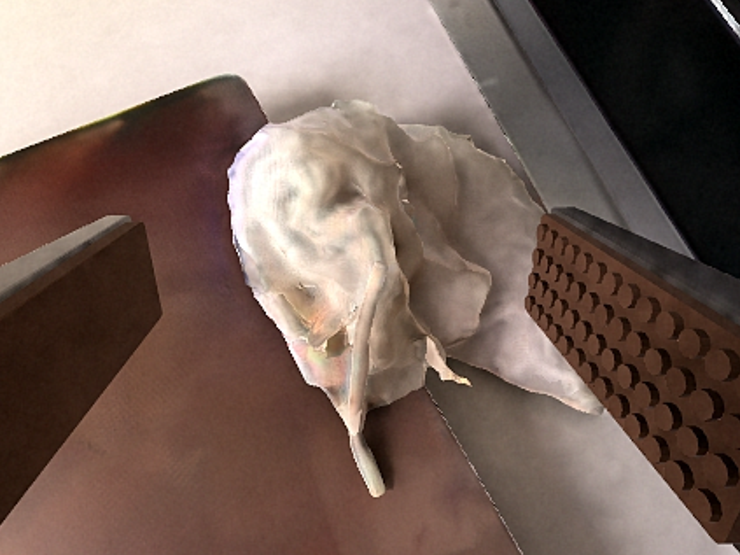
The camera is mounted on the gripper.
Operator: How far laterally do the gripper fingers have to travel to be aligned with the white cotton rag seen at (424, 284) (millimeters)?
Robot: 28 millimeters to the right
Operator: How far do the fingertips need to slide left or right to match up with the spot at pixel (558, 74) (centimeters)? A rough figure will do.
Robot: 10 centimeters to the right
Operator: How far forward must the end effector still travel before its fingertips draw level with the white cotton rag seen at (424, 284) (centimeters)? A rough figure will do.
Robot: 5 centimeters
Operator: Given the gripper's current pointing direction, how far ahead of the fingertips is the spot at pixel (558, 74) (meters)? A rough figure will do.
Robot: 0.14 meters
